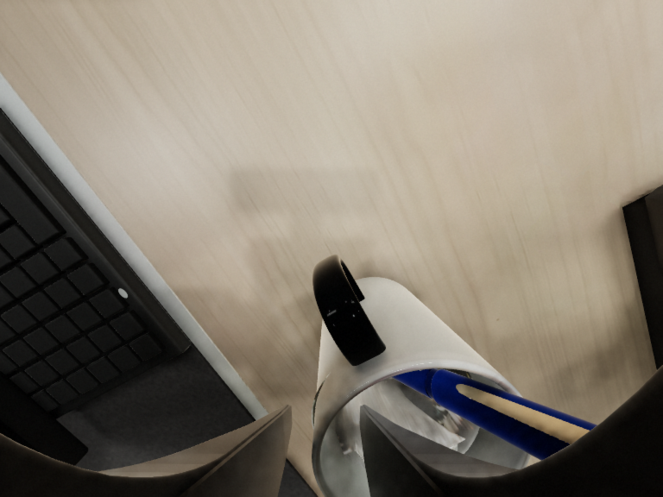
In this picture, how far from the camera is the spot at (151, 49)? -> 11.7 centimetres
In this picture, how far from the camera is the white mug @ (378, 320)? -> 9.1 centimetres
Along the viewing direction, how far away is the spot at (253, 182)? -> 13.4 centimetres
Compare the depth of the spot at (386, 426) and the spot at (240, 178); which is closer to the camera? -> the spot at (386, 426)
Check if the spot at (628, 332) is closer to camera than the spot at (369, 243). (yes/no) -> no
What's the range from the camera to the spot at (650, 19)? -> 12.2 centimetres
